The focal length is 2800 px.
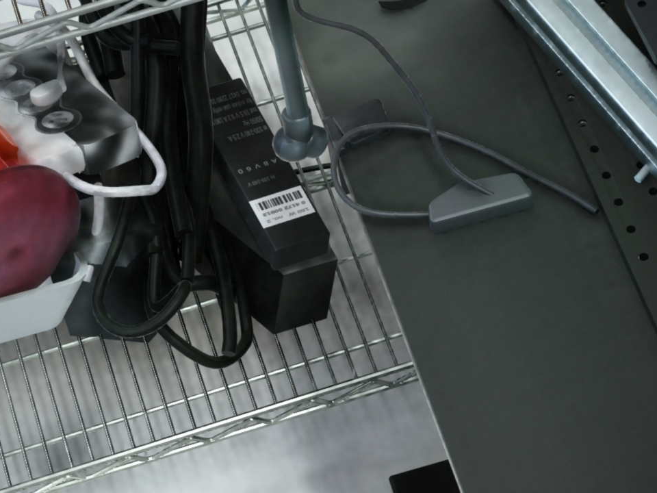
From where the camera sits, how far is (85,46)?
2.75 meters

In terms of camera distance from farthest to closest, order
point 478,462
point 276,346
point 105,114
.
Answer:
point 276,346, point 105,114, point 478,462

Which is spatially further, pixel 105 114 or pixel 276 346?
pixel 276 346

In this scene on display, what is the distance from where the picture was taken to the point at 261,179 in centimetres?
266.2

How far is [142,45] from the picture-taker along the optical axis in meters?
2.69

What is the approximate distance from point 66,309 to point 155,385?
17.3cm

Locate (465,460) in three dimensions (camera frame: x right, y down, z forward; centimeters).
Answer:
(9.1, 14.1, 185.1)

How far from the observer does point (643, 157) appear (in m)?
1.96

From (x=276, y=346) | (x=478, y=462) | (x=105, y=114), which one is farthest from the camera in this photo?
(x=276, y=346)

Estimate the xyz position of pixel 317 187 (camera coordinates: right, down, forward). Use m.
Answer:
(-0.011, -0.059, 2.844)

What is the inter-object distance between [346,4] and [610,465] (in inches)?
18.03

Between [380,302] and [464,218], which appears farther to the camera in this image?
[380,302]

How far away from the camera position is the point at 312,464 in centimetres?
274.2

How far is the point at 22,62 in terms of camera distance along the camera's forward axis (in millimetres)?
2748

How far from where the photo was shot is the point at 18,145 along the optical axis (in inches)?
103.12

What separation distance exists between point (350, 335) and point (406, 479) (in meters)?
0.25

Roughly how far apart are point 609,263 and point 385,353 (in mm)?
895

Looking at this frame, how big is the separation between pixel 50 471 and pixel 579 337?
2.863 ft

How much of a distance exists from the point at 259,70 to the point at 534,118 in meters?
1.07

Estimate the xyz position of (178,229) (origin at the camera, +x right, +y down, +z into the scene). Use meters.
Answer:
(-0.141, -0.016, 2.626)

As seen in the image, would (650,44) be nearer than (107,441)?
Yes

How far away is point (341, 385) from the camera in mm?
2656

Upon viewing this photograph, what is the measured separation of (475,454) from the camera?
6.079ft
